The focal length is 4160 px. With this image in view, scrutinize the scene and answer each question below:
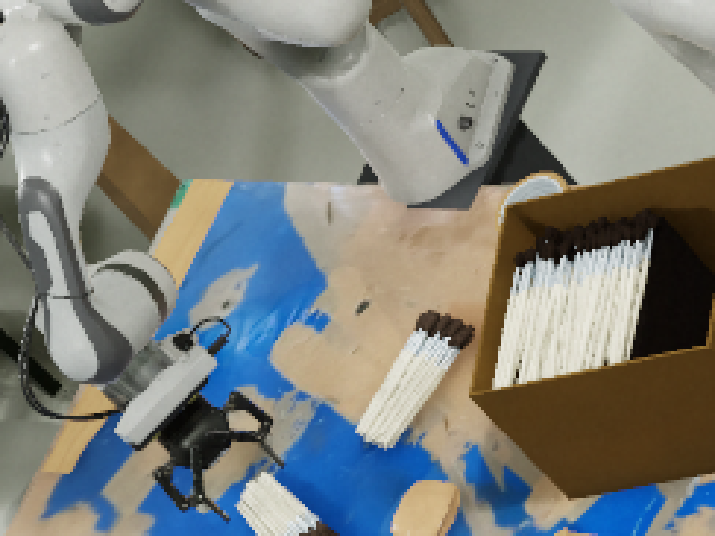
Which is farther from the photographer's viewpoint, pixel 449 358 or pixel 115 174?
pixel 115 174

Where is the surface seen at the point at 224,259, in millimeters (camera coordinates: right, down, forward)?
(-166, -11, 5186)

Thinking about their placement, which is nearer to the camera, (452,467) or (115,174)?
(452,467)

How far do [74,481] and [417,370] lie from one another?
52.1 cm

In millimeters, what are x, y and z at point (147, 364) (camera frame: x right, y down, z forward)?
(-242, 112, 4812)

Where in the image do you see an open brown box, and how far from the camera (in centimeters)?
[654,434], 447.3 centimeters

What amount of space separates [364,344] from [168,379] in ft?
0.959

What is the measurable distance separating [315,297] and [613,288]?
2.173ft

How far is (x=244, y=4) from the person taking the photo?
4.773m

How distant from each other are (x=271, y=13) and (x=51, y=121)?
1.051 feet

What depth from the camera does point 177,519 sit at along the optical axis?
496.0 cm

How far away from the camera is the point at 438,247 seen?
196.14 inches

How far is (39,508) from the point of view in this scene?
16.752ft

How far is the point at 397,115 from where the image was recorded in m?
4.964

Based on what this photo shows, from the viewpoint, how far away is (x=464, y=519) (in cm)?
468.9

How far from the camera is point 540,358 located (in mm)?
4480

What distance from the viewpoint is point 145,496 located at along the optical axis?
16.452 ft
